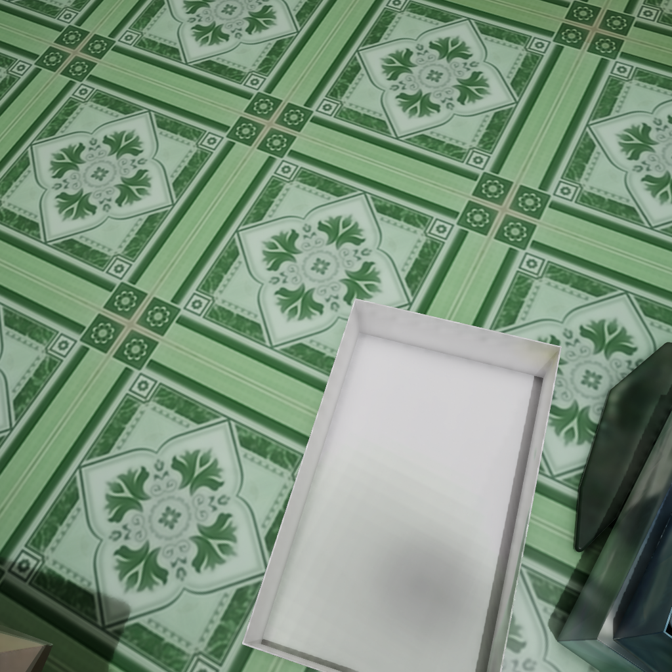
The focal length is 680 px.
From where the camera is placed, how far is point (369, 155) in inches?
31.94

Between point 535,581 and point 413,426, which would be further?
point 413,426

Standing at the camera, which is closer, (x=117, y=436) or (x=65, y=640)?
(x=65, y=640)

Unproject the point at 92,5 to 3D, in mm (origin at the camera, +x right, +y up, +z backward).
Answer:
(-341, 464, -957)

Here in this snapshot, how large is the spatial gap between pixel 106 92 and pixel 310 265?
38.4 cm

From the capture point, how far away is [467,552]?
0.613m

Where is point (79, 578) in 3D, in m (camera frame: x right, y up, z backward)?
(-0.237, -0.224, -0.630)

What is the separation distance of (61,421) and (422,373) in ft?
1.221

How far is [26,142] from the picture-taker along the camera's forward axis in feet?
2.819

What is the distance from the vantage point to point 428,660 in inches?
22.81

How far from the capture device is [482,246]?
0.748 m

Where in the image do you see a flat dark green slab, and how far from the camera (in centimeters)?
(640, 426), 64.4 centimeters

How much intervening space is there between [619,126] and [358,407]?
1.514 ft

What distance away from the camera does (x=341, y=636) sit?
0.592 metres

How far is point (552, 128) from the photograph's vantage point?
0.808 metres

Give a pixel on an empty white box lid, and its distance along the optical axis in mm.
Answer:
(423, 562), 613 mm

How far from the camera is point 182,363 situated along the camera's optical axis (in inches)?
28.15

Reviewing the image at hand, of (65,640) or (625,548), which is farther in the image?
(65,640)

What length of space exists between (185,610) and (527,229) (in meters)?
0.522
